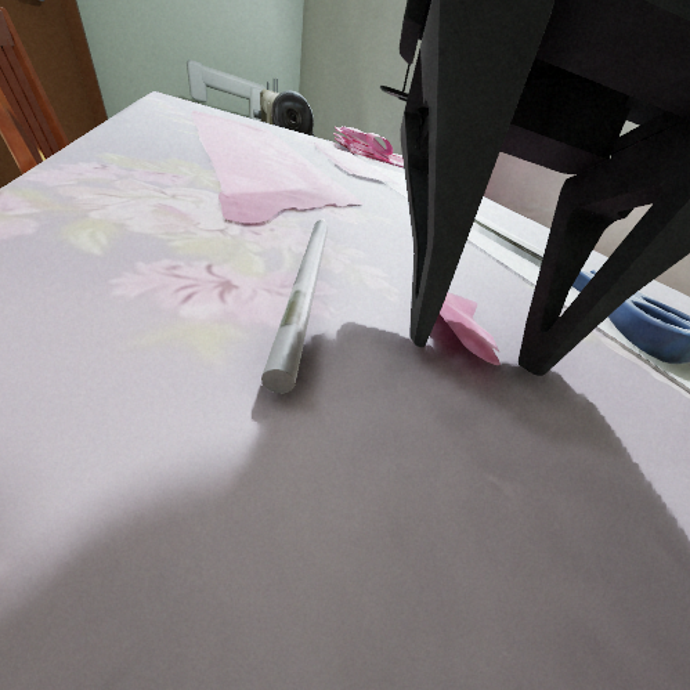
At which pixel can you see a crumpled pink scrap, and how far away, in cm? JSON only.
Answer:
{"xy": [484, 345], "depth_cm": 10.3}

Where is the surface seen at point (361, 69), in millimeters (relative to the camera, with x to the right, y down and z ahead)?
(98, -1048, 1308)

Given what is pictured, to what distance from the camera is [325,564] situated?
0.155 feet

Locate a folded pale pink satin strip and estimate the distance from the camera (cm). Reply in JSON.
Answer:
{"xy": [328, 154], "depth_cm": 48.9}

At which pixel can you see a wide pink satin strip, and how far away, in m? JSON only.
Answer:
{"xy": [232, 145], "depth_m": 0.352}

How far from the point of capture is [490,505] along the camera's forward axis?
59mm

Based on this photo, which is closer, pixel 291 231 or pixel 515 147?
pixel 515 147

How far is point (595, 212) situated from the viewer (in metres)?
0.103

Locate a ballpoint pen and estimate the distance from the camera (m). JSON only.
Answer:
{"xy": [292, 328], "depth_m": 0.087}

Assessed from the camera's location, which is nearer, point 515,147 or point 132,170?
point 515,147

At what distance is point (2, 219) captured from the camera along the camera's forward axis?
0.422ft

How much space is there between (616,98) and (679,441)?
0.119 metres

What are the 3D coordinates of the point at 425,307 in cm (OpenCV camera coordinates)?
(2.6, -1.0, 8.9)

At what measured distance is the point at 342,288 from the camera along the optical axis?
13.7cm

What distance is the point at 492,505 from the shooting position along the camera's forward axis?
0.060m

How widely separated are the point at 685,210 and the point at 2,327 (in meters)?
0.165

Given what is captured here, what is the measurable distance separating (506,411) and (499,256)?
19.2cm

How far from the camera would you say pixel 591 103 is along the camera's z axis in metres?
0.095

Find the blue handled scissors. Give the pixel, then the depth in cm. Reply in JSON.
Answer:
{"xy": [657, 339], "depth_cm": 13.5}

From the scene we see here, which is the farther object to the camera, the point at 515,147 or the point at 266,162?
the point at 266,162

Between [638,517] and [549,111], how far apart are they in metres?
0.125

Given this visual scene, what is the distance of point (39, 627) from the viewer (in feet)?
0.129
